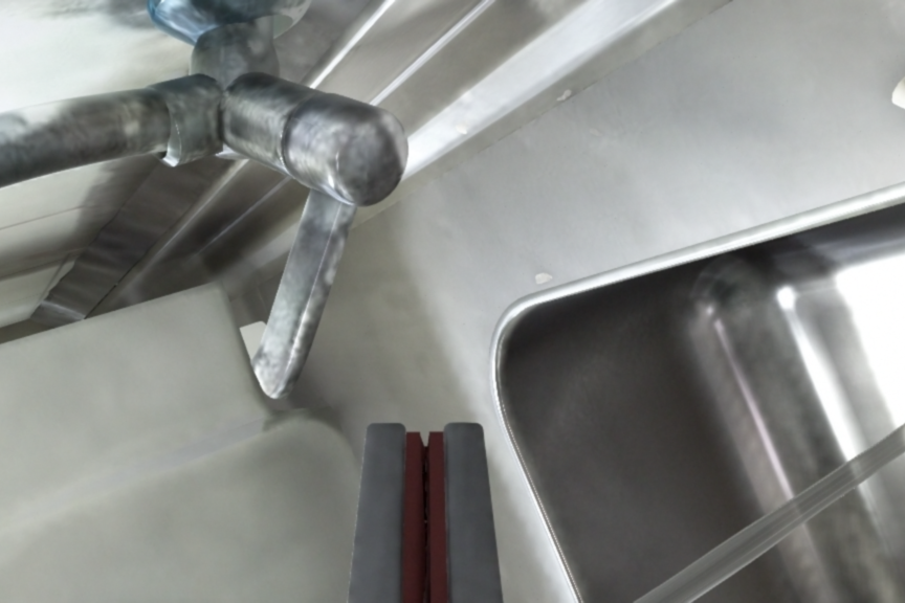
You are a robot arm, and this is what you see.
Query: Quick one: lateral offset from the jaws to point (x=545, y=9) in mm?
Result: right: 36
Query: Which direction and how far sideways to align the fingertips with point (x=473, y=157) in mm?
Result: right: 18
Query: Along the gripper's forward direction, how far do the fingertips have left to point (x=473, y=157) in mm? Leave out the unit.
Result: 206
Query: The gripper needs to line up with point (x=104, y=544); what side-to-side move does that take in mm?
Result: left: 163
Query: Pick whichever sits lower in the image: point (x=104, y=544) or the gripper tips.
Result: point (x=104, y=544)
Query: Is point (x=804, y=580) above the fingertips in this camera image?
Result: no
